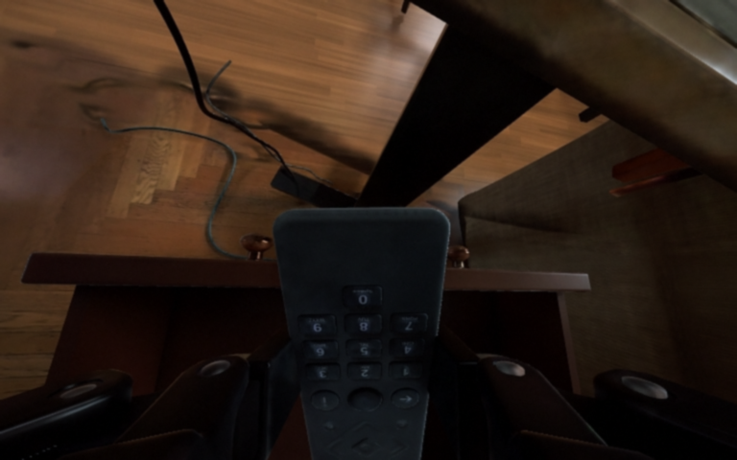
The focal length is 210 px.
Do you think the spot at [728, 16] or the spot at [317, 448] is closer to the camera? The spot at [317, 448].
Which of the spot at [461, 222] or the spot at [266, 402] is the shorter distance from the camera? The spot at [266, 402], I think.
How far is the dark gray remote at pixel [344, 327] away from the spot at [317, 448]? I get 0.06m.
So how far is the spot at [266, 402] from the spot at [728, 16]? My estimate is 0.30m.
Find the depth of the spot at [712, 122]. I'd say 0.15m.
